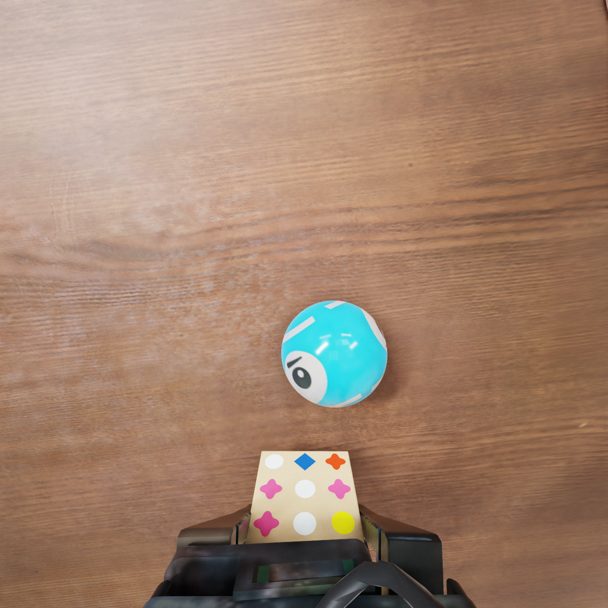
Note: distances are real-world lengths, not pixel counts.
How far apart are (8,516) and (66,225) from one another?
0.244m

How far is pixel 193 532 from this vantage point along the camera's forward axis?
111 millimetres

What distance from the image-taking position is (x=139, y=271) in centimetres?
18.4

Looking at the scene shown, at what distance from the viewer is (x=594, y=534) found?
23.7 centimetres

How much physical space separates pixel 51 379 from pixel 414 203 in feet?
0.880

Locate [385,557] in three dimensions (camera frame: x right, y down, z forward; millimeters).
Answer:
(31, 96, 110)

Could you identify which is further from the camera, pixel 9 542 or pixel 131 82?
pixel 9 542

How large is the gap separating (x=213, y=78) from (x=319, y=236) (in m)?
0.102

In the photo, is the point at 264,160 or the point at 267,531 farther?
the point at 264,160

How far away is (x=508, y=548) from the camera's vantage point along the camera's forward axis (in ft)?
0.791

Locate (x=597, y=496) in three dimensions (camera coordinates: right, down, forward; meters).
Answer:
(0.228, 0.149, 0.227)

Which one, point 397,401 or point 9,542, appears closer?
point 397,401

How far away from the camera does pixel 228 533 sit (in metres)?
0.111

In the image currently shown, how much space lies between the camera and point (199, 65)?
155 millimetres

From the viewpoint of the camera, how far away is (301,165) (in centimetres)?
16.8

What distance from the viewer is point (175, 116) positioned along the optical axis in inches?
6.36

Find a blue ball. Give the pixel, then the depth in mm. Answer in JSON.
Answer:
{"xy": [317, 358], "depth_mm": 139}

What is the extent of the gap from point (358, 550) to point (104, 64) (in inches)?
10.01
